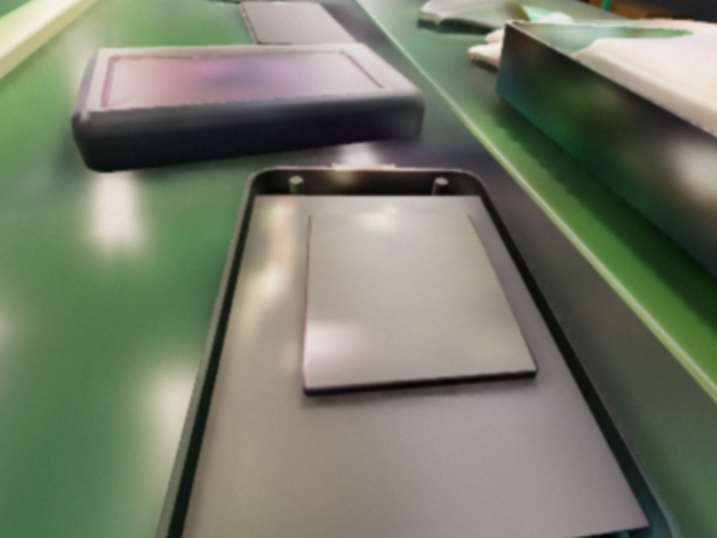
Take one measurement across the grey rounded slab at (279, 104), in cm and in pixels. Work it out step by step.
Actual size ~ 19.2 cm
Edge pixels: (71, 111), (424, 100)
Size in pixels = sqrt((424 - 71)**2 + (111 - 100)**2) = 353 px
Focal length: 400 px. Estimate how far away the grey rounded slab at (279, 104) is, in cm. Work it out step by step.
Distance = focal length * actual size / size in pixels = 400 * 19.2 / 353 = 21.8 cm
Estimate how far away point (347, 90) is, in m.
0.26
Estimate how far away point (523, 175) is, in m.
0.25
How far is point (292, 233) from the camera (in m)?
0.17
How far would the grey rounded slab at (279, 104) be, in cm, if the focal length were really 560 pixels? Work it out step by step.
Distance = focal length * actual size / size in pixels = 560 * 19.2 / 353 = 30.5 cm
